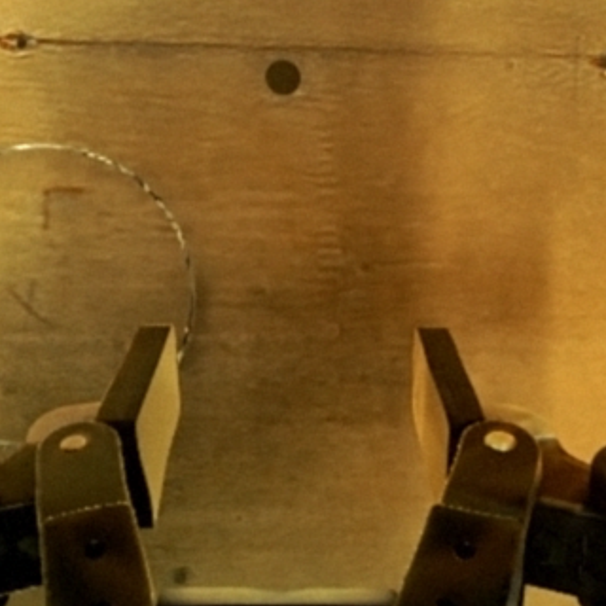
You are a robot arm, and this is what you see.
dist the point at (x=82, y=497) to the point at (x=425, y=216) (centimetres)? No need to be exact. 13
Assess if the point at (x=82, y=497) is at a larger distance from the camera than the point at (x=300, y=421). no
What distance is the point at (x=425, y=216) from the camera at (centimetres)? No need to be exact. 21
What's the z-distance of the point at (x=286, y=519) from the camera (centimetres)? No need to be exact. 22
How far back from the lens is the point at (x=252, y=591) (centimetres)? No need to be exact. 10
